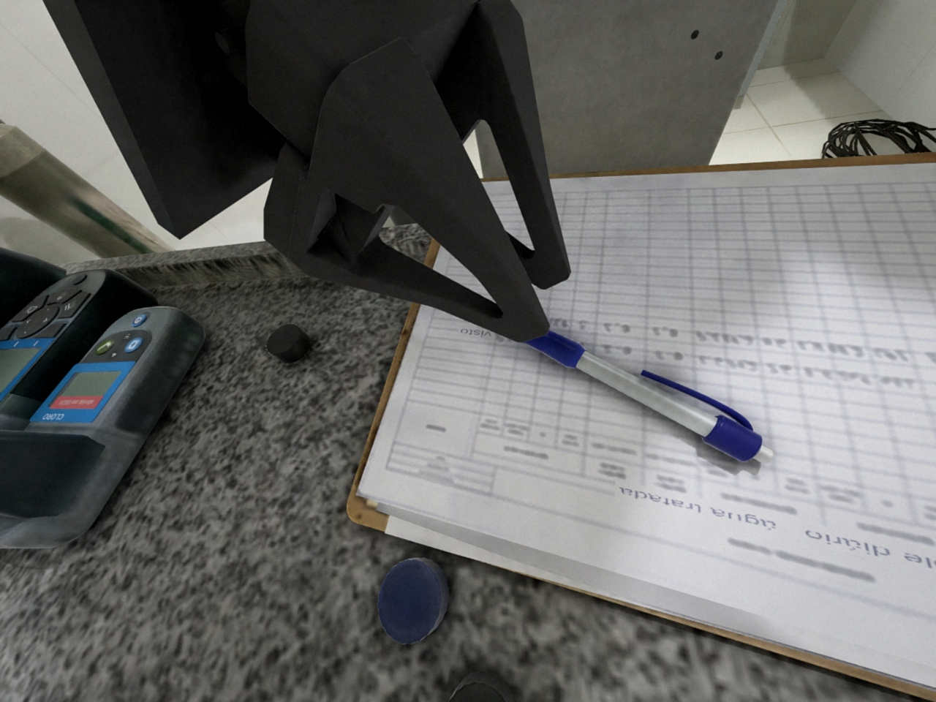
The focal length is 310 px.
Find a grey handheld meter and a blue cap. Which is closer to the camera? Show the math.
Grey handheld meter: pixel (111, 409), depth ~ 18.5 cm
Blue cap: pixel (407, 602), depth ~ 11.9 cm
Compare the depths: 11.9 < 18.5
Closer to the camera: blue cap
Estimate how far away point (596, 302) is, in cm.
16.0
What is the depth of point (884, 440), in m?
0.11
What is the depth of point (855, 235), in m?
0.14
